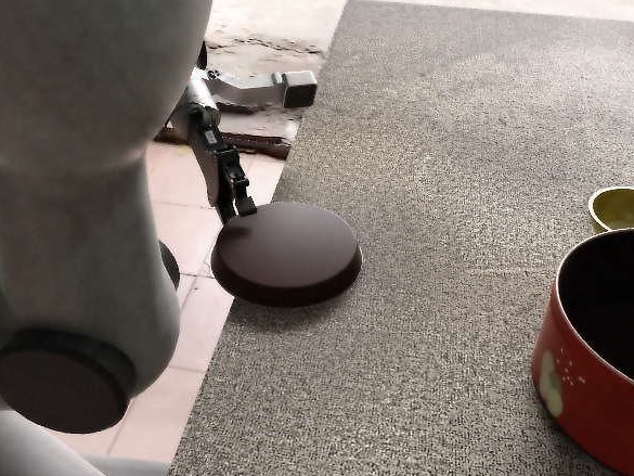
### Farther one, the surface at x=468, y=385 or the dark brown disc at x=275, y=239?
the dark brown disc at x=275, y=239

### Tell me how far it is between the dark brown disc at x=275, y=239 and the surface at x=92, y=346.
26.2 cm

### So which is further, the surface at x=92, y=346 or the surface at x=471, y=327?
the surface at x=471, y=327

